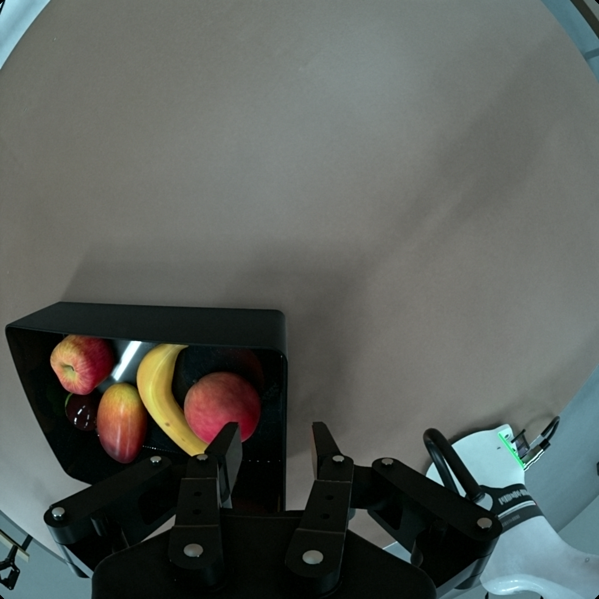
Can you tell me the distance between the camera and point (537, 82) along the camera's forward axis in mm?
219

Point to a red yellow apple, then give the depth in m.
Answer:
(72,369), 0.250 m

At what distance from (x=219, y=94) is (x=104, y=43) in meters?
0.20

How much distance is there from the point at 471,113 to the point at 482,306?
23.4 centimetres

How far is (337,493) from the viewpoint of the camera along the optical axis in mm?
73

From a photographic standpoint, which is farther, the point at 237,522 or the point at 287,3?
the point at 287,3

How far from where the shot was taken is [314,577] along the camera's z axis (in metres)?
0.04

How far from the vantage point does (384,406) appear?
1.131 feet

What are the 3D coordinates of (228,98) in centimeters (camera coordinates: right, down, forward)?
(-7.2, -20.3, 23.7)

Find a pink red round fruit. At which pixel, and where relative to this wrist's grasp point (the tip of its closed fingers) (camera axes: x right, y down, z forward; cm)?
(226, 398), offset (-5.8, 1.8, 11.6)

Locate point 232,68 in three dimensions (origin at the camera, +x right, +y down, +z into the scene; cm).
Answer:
(-6.9, -23.8, 22.7)

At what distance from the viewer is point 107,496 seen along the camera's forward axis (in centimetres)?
6.4

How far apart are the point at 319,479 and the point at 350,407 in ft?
0.89

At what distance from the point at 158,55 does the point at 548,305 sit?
599 millimetres

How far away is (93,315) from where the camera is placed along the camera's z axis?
24.9cm

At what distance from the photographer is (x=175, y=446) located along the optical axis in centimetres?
35.4

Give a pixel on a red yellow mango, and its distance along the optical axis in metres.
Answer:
(117,416), 0.273 metres

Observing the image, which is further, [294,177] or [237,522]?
[294,177]

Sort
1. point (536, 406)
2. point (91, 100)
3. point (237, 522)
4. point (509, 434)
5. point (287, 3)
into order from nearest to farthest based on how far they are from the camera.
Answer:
point (237, 522)
point (287, 3)
point (91, 100)
point (509, 434)
point (536, 406)

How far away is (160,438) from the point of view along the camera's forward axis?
350 mm
